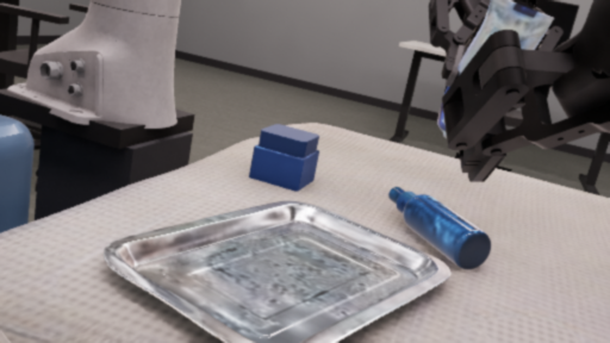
Between the steel tray seen at x=237, y=293 and the dark blue box seen at x=285, y=167, which is at greater depth? the dark blue box
Is the blue spray bottle seen at x=459, y=248 nearer than 130 cm to the camera or not? Answer yes or no. yes
the camera and the point at x=366, y=313 more than 18 cm apart? Answer yes or no. yes
Work out how far the point at x=344, y=326 is from the camera's viewpoint. Give it in centimeters. around 42.1 cm
